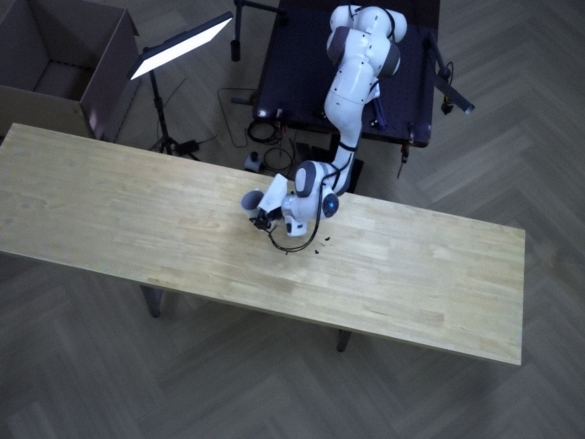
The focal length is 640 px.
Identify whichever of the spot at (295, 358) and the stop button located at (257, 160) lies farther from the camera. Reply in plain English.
The stop button located at (257, 160), I'd say.

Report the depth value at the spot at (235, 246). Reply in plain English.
It's 2.19 m away.

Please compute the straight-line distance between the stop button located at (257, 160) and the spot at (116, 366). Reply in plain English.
I'd say 1.18 m.

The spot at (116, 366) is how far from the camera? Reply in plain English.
I'd say 2.65 m.

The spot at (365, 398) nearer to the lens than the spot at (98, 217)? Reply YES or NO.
NO

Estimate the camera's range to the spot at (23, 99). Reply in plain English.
Maybe 2.76 m.

